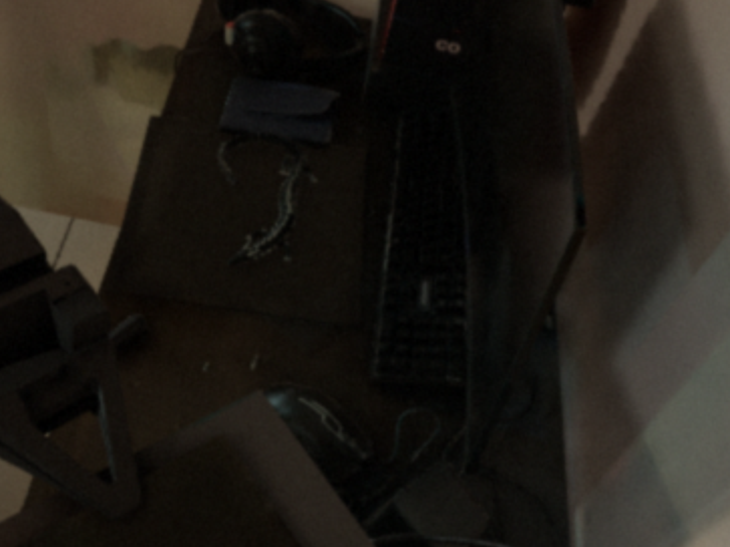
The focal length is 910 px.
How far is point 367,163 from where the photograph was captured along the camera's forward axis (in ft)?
3.860

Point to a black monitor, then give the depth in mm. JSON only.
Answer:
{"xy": [521, 97], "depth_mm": 798}

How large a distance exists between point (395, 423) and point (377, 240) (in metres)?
0.252

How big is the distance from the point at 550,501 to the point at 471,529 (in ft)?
0.565

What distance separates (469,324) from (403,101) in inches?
16.93

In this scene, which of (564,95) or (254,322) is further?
(254,322)

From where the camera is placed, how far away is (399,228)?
107.5cm

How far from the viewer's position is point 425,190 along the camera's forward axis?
1135 millimetres

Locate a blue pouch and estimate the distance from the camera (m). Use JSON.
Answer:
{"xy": [286, 111], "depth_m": 1.176}

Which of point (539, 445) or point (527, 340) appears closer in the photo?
point (527, 340)

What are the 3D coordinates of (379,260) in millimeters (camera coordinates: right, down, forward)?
(16, -15, 1075)

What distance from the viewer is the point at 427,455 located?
3.016 feet

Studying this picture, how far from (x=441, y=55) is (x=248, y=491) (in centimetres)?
86.9

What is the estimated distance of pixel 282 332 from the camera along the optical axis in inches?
38.57

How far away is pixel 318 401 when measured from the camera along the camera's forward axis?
889 millimetres

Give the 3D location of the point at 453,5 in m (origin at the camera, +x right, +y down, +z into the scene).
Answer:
(0.108, -0.328, 1.133)

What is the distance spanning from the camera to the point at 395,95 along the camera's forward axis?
4.017ft

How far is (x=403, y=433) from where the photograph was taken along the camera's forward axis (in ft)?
3.051
